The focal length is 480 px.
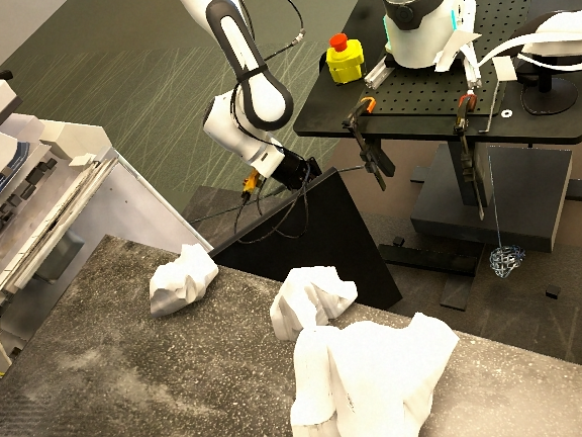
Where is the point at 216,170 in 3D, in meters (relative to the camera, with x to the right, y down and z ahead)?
(-0.359, -0.234, 2.361)

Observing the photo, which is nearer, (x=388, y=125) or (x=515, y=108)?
(x=515, y=108)

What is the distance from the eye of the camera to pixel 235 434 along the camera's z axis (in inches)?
23.78

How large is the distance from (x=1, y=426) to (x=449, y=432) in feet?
2.236

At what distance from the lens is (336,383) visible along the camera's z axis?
503 millimetres

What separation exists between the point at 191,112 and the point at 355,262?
1798 mm

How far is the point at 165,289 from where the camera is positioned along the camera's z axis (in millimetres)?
707

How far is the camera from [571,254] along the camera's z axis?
1.407 metres

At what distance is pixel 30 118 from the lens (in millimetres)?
1190

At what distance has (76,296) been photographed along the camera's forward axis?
88.3 centimetres

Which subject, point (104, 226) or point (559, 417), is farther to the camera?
point (104, 226)

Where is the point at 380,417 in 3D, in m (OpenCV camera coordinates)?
(0.092, 0.204, 0.488)

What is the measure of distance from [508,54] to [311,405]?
25.63 inches

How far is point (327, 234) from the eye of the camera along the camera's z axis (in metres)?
1.173

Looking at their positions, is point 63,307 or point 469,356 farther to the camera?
point 63,307

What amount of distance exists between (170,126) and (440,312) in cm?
190.7

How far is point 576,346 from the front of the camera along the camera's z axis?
4.142 feet
